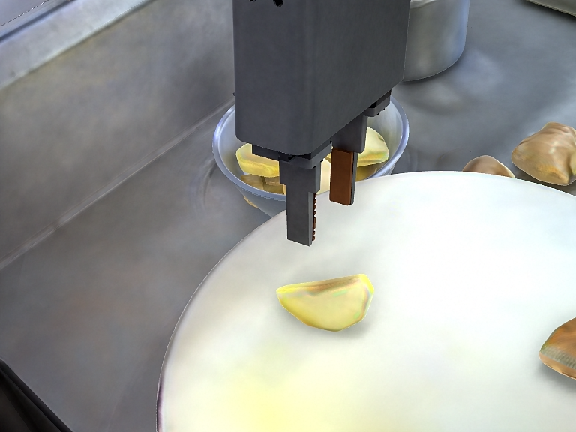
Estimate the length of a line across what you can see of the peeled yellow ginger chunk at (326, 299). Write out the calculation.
Physical size ~ 3.6 cm
Endpoints: (323, 280), (331, 331)
Size in pixels = sqrt((331 - 323)**2 + (331 - 280)**2) = 52 px
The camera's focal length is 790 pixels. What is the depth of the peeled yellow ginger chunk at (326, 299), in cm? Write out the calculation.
Depth = focal length * physical size / size in pixels = 790 * 3.6 / 52 = 54.7 cm
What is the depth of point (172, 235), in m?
0.740
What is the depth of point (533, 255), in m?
0.564
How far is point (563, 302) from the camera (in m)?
0.532
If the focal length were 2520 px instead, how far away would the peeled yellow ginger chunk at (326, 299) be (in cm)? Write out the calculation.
Depth = focal length * physical size / size in pixels = 2520 * 3.6 / 52 = 174.5 cm
